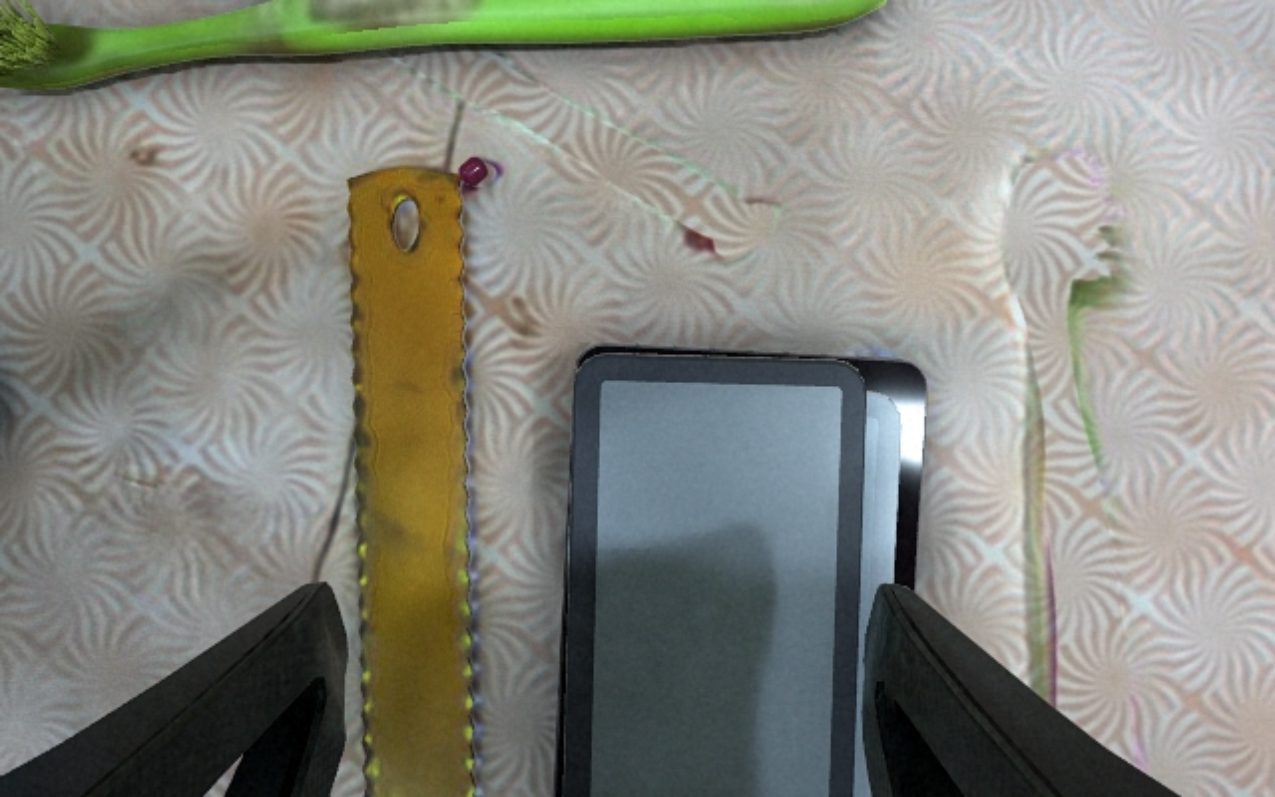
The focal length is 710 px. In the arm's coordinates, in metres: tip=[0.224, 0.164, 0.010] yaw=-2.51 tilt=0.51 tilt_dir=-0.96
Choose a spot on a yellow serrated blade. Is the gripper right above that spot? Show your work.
Yellow serrated blade: pixel (427, 357)
Spot straight below the gripper: (606, 567)
Offset right in the image ~ -0.039 m
Offset up in the image ~ 0.038 m
Image right, in the arm's axes = (cos(yaw), sin(yaw)) = (cos(-2.51), sin(-2.51)) = (-0.807, -0.590)
Image up, in the arm's axes = (-sin(yaw), cos(yaw)) = (0.590, -0.807)
Move = offset right * image right + offset up * image up = -0.039 * (-0.807, -0.590) + 0.038 * (0.590, -0.807) = (0.054, -0.008) m
Target = tip + move = (0.224, 0.164) + (0.054, -0.008) = (0.278, 0.156) m
Distance to move = sqrt(0.054**2 + (-0.008)**2) = 0.055 m
Lined up (within 0.02 m)? 0.055 >= 0.02, so no
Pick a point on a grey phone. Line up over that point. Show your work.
Grey phone: pixel (720, 670)
Spot straight below the gripper: (606, 567)
Offset right in the image ~ 0.020 m
Offset up in the image ~ -0.020 m
Image right, in the arm's axes = (cos(yaw), sin(yaw)) = (cos(-2.51), sin(-2.51)) = (-0.807, -0.590)
Image up, in the arm's axes = (-sin(yaw), cos(yaw)) = (0.590, -0.807)
Move = offset right * image right + offset up * image up = 0.020 * (-0.807, -0.590) + (-0.020) * (0.590, -0.807) = (-0.028, 0.004) m
Target = tip + move = (0.224, 0.164) + (-0.028, 0.004) = (0.196, 0.168) m
Distance to move = sqrt((-0.028)**2 + 0.004**2) = 0.028 m
Lined up already (within 0.02 m)? 0.028 >= 0.02, so no
